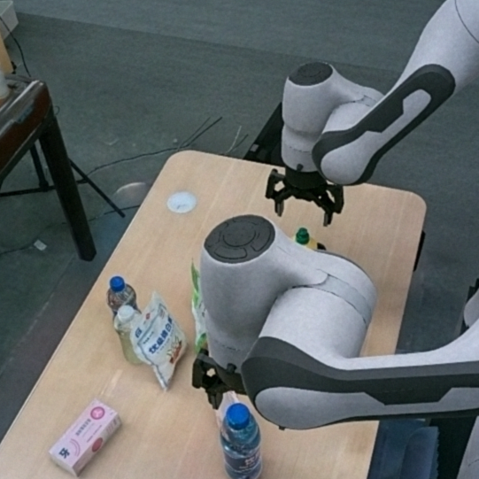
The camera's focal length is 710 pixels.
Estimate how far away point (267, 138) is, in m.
2.534
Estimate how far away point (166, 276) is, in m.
1.646
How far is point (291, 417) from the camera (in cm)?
63.1
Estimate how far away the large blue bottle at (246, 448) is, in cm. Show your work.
True size ≈ 6.5 cm
Opposite edges: (223, 451), (260, 447)
Size in pixels = √((260 − 223)² + (451 − 447)²) = 37 px
Distance from the camera = focal length × true size / size in pixels = 710 × 6.5 / 37 = 124.7 cm
